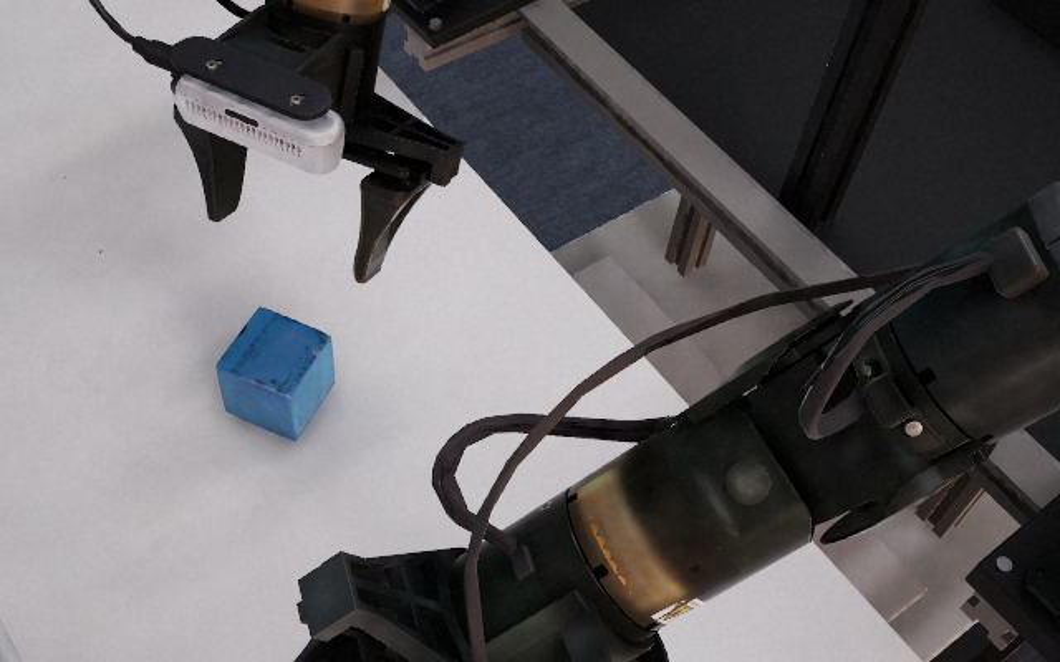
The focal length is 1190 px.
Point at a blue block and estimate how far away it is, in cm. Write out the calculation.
Position in the image: (287, 394)
Endpoints: (252, 423), (299, 321)
Span in the image = √((299 − 252)² + (423 − 321)²) = 112 px
Actual span ≈ 6.9 cm
Depth = focal length × actual span / span in the image = 1190 × 6.9 / 112 = 73.3 cm
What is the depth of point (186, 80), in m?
0.544
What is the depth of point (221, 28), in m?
0.926
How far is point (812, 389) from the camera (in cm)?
32.5
